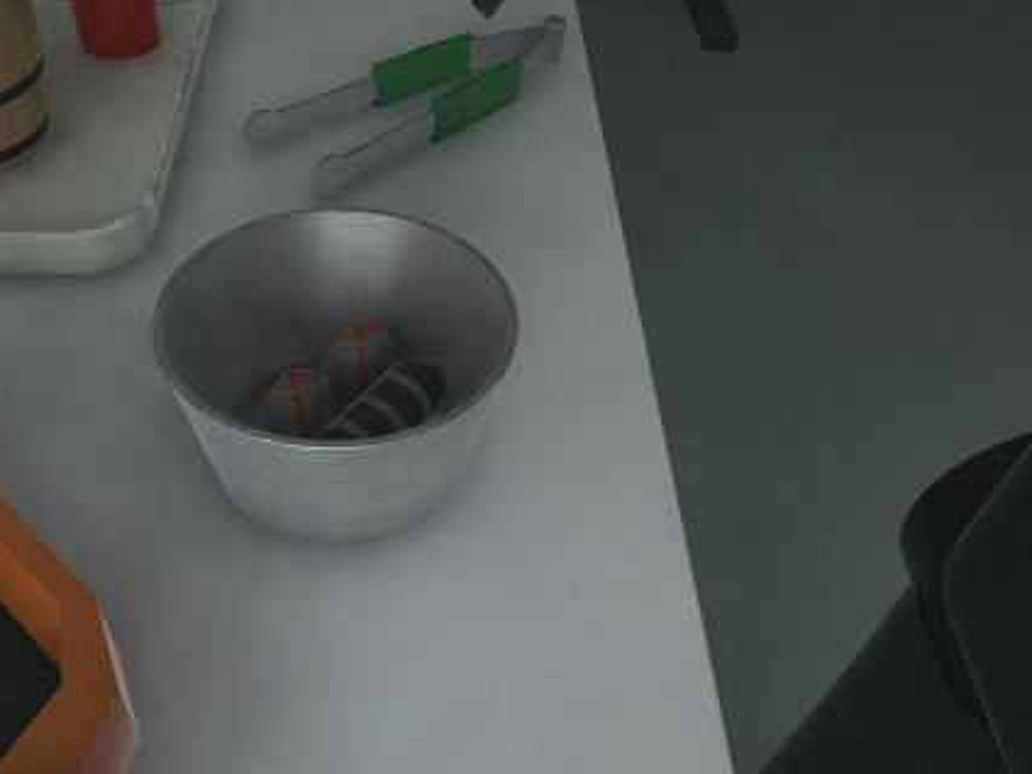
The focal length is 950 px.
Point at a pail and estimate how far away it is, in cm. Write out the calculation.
Position in the image: (228, 321)
Edges: (200, 444), (504, 280)
Size in the image = √((504 − 200)² + (444 − 280)²) = 345 px
Actual size ≈ 10.9 cm
Distance from the camera = focal length × actual size ÷ size in the image = 950 × 10.9 ÷ 345 = 30.0 cm
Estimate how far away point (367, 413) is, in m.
0.312
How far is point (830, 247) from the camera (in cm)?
166.1
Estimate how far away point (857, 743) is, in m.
0.450
